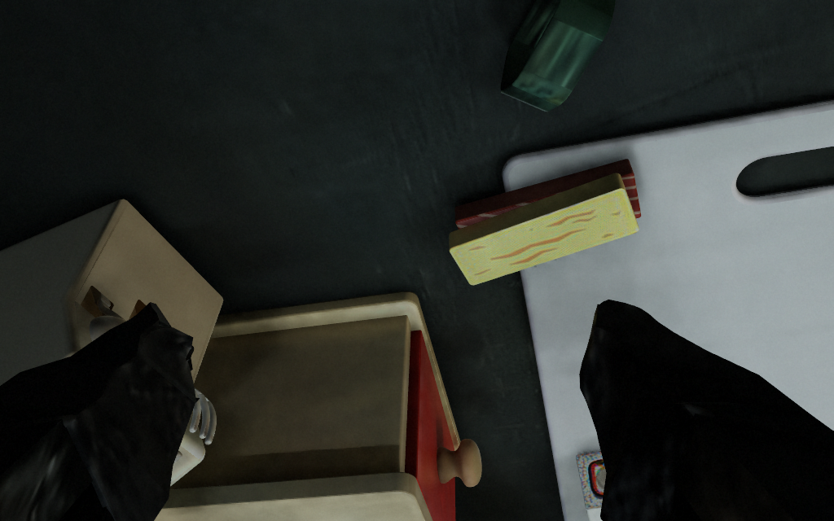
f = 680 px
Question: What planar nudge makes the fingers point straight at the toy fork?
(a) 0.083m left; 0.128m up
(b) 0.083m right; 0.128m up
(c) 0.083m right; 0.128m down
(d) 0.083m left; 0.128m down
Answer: (d)

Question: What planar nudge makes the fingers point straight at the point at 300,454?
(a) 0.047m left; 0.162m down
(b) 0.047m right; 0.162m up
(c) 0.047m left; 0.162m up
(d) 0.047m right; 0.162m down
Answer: (a)

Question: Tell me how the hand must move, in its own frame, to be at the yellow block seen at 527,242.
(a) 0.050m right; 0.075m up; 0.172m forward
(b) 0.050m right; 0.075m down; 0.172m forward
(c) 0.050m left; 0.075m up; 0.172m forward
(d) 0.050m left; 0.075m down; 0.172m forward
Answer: (b)

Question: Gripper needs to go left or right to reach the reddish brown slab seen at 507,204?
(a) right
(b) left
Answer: (a)

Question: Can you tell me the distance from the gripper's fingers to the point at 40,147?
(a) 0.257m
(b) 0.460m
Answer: (a)

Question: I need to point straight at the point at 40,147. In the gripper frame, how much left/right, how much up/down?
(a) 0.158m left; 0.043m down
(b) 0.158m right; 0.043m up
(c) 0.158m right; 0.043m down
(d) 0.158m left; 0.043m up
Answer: (a)

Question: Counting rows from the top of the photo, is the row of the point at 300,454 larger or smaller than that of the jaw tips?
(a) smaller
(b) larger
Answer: (b)

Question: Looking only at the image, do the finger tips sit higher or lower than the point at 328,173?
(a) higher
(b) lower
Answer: (b)

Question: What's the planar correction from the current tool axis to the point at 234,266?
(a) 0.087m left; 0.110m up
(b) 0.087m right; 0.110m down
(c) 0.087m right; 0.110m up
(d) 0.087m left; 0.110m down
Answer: (d)

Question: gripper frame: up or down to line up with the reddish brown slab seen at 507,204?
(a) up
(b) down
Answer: (b)

